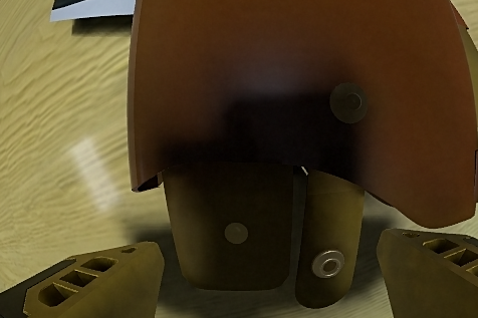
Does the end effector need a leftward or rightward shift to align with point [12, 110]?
Left.
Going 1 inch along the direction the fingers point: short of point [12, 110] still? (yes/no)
Yes.
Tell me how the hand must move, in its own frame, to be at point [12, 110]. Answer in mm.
Left: 201 millimeters / up: 55 millimeters / forward: 50 millimeters.
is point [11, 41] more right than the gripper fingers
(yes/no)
No.
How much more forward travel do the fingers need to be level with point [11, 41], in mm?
Roughly 68 millimeters.
